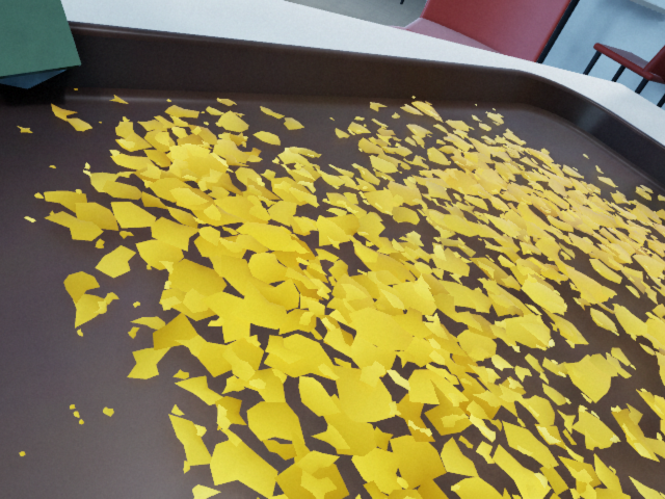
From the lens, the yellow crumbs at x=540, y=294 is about 0.162 m away.
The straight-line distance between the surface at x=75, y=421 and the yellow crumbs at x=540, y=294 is 0.122 m.
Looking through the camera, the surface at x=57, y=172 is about 0.136 m away.
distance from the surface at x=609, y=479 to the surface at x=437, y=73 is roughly 0.200 m
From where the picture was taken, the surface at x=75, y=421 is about 0.092 m away.
